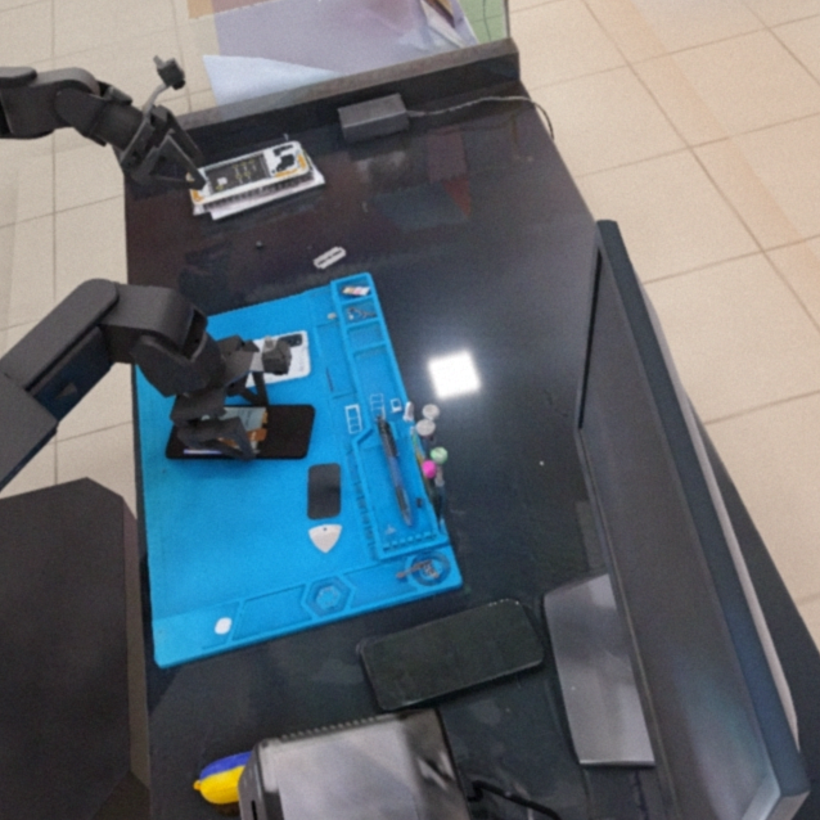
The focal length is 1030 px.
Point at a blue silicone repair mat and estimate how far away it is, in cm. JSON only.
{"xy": [225, 523], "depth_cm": 108.0}
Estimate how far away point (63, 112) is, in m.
1.238
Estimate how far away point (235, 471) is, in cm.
112.3
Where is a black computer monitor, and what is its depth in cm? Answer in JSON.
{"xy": [666, 626], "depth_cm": 74.1}
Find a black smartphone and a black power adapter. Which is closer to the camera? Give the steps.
Black smartphone: pixel (397, 681), depth ≈ 93.1 cm
Black power adapter: pixel (365, 124), depth ≈ 146.3 cm
Comparison: 93.1 < 146.3
Answer: black smartphone
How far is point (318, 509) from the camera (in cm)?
107.3
